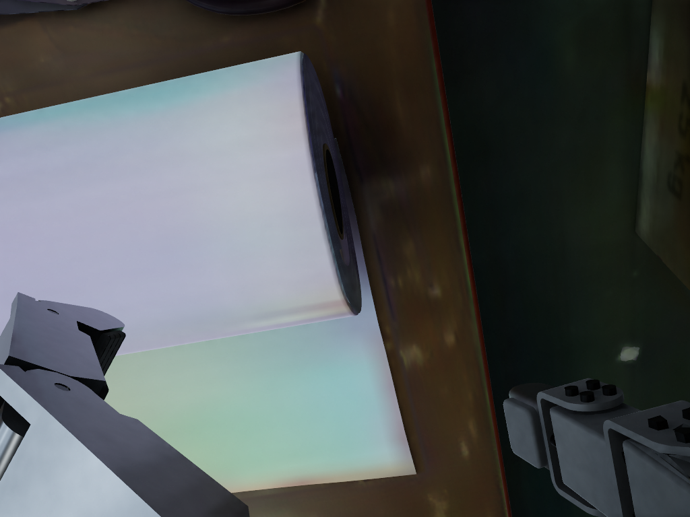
point x=602, y=194 depth - 1335 millimeters
lens-to-point x=289, y=415 distance - 506 millimeters
point x=11, y=79 to point x=289, y=415 straight line - 318 millimeters
